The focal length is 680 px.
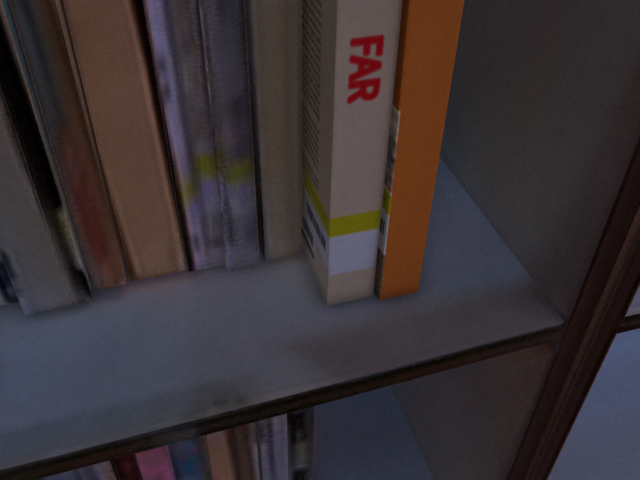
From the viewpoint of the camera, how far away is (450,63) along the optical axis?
284 millimetres

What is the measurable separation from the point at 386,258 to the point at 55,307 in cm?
17.6

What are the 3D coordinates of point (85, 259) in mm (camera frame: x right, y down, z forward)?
(-123, 10, 357)

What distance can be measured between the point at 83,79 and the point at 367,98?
4.83 inches

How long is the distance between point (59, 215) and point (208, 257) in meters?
0.09

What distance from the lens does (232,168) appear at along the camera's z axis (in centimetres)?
34.1

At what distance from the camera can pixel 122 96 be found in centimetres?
30.5

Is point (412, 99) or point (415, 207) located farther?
point (415, 207)

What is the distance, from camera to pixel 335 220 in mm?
327

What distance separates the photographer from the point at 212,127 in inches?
12.79

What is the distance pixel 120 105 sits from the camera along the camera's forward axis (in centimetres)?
30.8

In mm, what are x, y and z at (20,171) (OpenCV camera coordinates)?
(-133, -30, 303)

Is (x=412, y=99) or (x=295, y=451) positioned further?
(x=295, y=451)

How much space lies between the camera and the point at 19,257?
1.091 feet

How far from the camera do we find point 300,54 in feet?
1.02

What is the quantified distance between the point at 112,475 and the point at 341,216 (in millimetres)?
275

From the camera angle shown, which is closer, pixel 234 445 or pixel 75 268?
pixel 75 268
